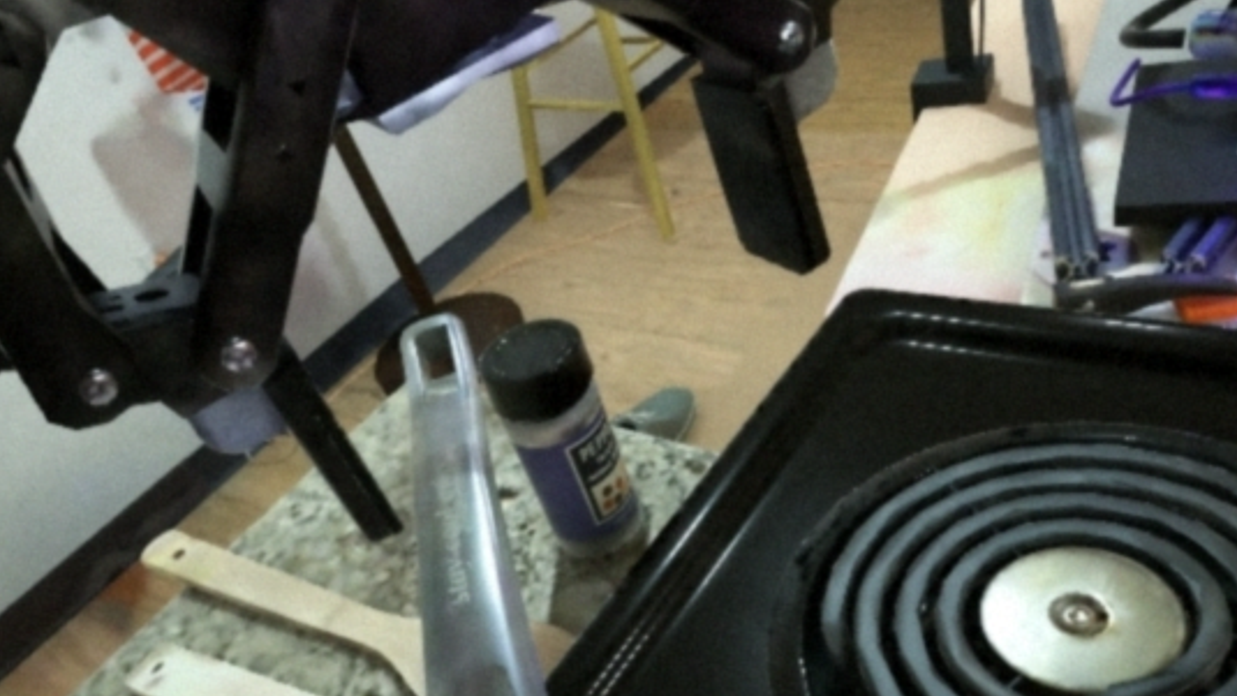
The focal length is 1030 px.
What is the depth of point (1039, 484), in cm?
34.1
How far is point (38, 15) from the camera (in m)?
0.129
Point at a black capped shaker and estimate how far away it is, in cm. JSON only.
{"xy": [579, 438], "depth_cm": 42.6}
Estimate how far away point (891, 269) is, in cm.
77.4
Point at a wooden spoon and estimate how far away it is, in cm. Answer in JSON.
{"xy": [329, 611], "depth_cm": 49.1}
